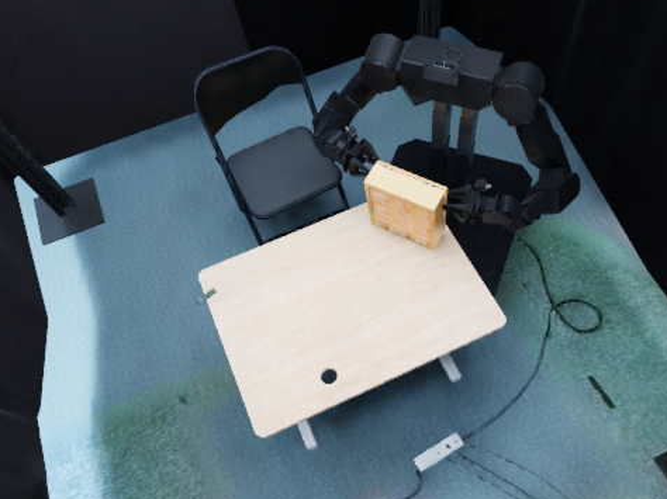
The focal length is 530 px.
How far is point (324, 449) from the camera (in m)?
2.051
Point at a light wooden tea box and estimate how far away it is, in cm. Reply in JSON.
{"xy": [396, 205], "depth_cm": 159.0}
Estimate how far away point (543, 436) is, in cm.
202.7
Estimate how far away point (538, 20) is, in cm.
232.0
